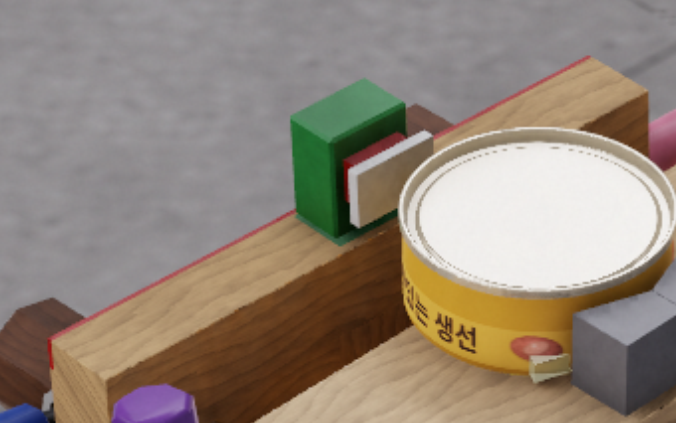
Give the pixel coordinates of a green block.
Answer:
[340, 195]

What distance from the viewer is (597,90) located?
4.577 ft

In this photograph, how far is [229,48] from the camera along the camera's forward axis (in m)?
3.25

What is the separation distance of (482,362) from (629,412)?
0.140ft

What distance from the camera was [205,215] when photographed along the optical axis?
10.153ft

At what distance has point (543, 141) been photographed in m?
1.32

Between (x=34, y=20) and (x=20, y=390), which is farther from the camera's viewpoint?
(x=34, y=20)

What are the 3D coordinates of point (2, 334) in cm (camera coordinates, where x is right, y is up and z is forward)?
(-9.5, -3.5, 136.5)

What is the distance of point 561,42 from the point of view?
3.25 m

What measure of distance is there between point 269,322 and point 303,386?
3.0 cm

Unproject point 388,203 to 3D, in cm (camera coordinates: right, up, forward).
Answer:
(1.4, 0.2, 133.1)

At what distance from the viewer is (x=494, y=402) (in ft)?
4.16

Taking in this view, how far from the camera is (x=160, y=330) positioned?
1310 mm

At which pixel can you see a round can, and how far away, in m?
(543, 245), 1.278 m

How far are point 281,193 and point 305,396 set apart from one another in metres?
1.84

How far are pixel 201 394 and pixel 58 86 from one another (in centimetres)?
190.5

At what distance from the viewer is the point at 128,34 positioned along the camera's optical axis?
326.3cm

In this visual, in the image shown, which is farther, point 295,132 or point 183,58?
point 183,58

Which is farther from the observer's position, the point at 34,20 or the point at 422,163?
the point at 34,20
